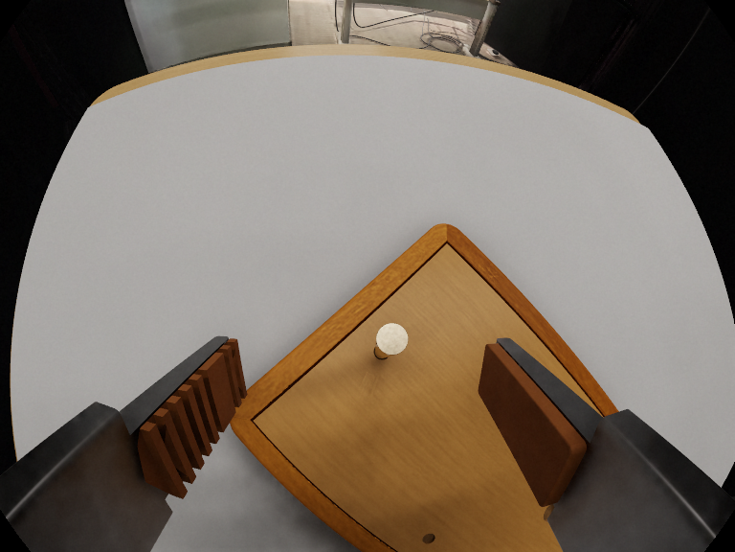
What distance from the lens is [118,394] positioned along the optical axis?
0.10m

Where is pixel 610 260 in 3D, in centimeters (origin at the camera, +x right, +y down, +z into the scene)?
(17.0, -1.1, 16.2)

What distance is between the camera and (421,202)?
15.4 cm

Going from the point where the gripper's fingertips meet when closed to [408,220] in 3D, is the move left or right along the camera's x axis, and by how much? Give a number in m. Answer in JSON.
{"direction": "right", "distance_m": 0.022}

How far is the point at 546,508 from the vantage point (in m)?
0.09

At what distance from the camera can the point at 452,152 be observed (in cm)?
17.2

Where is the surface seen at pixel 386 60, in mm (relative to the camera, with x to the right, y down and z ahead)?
(16, -180, 207)

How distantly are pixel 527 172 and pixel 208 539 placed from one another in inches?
10.87

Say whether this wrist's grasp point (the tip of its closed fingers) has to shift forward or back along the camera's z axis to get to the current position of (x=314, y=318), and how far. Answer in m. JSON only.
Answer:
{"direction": "forward", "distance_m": 0.057}

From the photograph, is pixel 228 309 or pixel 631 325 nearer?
pixel 228 309

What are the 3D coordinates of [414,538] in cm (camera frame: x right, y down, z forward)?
(1.7, 9.5, 7.9)

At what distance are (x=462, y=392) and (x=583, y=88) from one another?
1.48 m

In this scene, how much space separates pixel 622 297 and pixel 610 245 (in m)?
0.04

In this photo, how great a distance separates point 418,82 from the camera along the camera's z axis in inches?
7.81

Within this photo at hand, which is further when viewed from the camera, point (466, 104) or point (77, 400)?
point (466, 104)

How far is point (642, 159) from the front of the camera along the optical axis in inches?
9.21

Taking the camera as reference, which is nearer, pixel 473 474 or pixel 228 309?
pixel 473 474

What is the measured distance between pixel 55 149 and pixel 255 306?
147.6 cm

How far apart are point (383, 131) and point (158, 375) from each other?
7.10 inches

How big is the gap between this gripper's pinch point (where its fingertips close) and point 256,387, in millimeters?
46

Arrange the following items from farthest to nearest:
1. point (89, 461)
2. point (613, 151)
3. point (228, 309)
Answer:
point (613, 151), point (228, 309), point (89, 461)

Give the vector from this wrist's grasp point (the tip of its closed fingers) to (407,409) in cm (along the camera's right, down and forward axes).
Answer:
(1.5, 2.4, 2.8)

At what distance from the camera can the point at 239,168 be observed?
0.15 meters

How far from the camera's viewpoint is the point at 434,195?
15.7 cm

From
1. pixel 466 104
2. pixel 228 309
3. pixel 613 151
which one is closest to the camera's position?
pixel 228 309

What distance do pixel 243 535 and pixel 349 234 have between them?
14.8cm

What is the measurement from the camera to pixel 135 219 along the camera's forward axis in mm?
130
